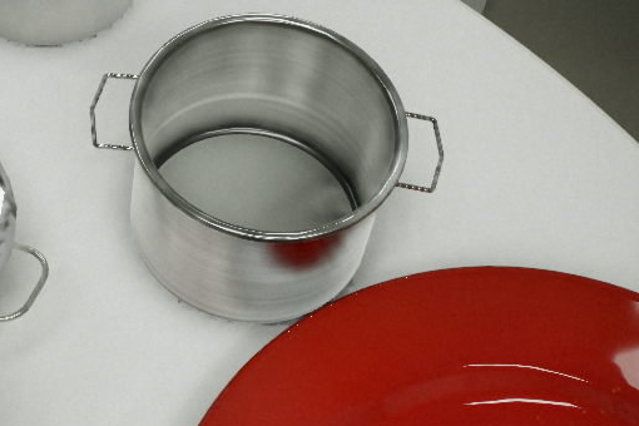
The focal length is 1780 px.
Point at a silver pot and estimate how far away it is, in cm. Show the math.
Location: (301, 105)
Endpoints: (144, 264), (355, 44)
Apparent size = sqrt((355 - 144)**2 + (264 - 44)**2) = 305 px
Actual size ~ 11.0 cm
Distance from the camera = focal length * actual size / apparent size = 1780 * 11.0 / 305 = 64.2 cm
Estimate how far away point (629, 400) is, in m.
0.64
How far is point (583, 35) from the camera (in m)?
1.71
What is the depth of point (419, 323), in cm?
63.6
